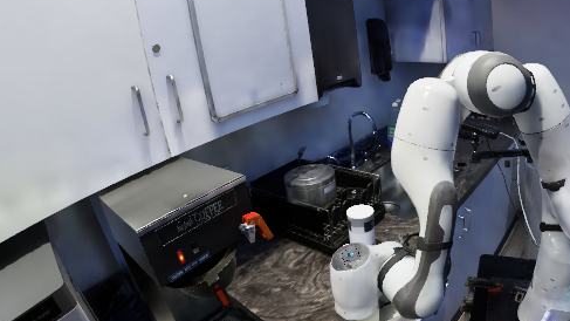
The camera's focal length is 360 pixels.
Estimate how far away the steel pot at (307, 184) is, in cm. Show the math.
Physical size ≈ 17.8 cm
Opposite edges: (288, 171), (336, 196)
Size in pixels = √((336 − 288)² + (196 − 171)²) = 54 px
Depth = focal length × physical size / size in pixels = 360 × 17.8 / 54 = 118.7 cm
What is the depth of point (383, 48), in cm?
160.9
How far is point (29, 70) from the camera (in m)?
0.473
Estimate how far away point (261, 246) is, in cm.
123.4
